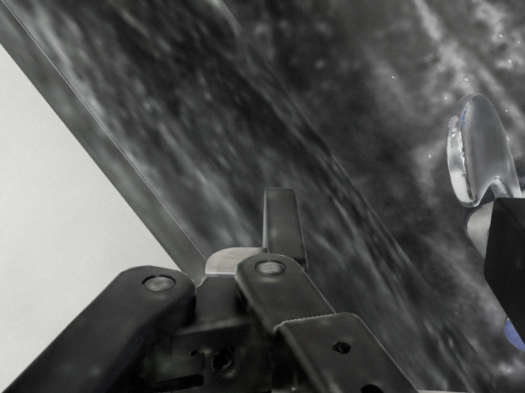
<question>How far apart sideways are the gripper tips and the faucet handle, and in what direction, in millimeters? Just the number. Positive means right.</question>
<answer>+20</answer>
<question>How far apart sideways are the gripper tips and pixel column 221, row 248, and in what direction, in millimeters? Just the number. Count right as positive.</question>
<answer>-44</answer>
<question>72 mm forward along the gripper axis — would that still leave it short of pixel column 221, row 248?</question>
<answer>No.</answer>
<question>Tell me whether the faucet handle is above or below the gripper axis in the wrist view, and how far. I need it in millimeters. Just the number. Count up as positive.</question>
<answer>+24</answer>
